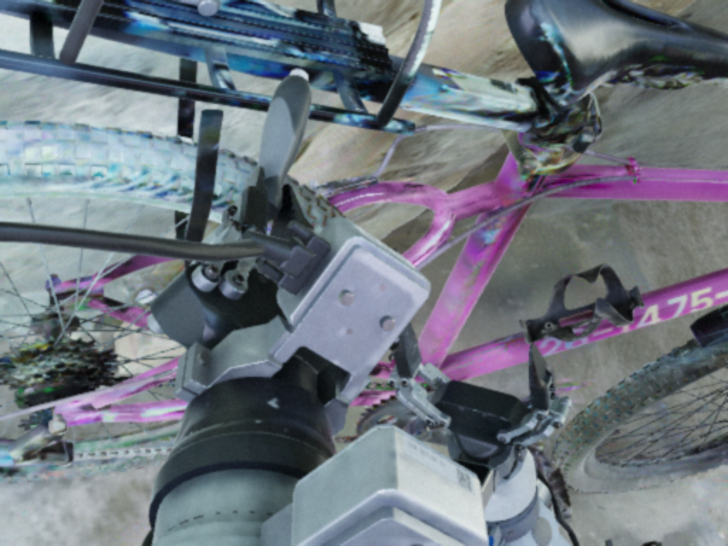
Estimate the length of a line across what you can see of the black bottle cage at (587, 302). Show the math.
Actual size ~ 14.0 cm
Edges: (520, 324), (638, 287)
Apparent size = sqrt((638 - 520)**2 + (324 - 287)**2) = 124 px
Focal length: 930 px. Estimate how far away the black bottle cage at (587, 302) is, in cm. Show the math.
Distance from the camera = focal length * actual size / apparent size = 930 * 14.0 / 124 = 105.0 cm
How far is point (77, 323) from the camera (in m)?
0.929
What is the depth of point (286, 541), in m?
0.266
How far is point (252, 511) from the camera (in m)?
0.292
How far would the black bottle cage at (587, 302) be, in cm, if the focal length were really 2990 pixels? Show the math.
Distance from the camera = focal length * actual size / apparent size = 2990 * 14.0 / 124 = 337.6 cm
